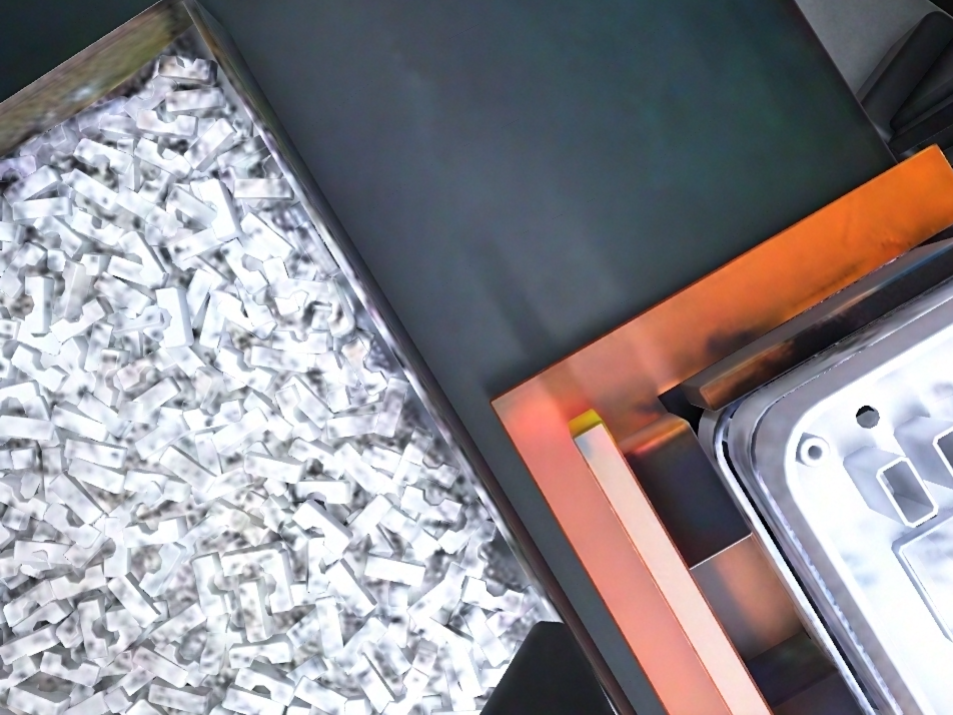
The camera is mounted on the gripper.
how far do my fingers have to go to hit the small white block, each way
Answer: left: 10.0 centimeters, then up: 4.3 centimeters, then forward: 12.7 centimeters
You're looking through the wrist camera. How would you move to aim straight at pixel (505, 73)?
Answer: left: 2.0 centimeters, then up: 7.6 centimeters
If the hand keeps moving straight where it points, how far until the fingertips are level with the orange fixture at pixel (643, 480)?
Answer: 9.4 centimeters
